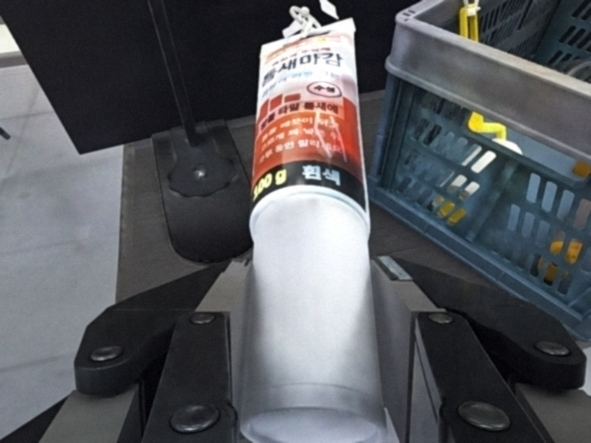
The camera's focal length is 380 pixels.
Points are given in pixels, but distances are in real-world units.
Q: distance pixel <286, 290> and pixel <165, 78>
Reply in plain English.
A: Going straight from pixel <286, 290> to pixel <165, 78> covers 13.7 inches.
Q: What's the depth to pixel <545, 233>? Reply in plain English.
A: Measured from the camera, pixel <545, 233> is 12.2 inches away.
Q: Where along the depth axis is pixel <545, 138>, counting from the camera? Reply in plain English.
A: The estimated depth of pixel <545, 138> from the camera is 7.8 inches.
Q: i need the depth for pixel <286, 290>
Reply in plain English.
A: Seen from the camera, pixel <286, 290> lies at a depth of 3.2 inches.
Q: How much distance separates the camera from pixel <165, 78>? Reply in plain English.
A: The camera depth at pixel <165, 78> is 14.5 inches.
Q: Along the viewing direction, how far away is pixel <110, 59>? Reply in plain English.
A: Pixel <110, 59> appears at a camera distance of 13.4 inches.
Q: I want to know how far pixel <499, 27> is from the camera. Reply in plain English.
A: The camera sees pixel <499, 27> at a depth of 13.0 inches.
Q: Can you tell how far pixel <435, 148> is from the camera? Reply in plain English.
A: The distance between the lens and pixel <435, 148> is 15.0 inches.
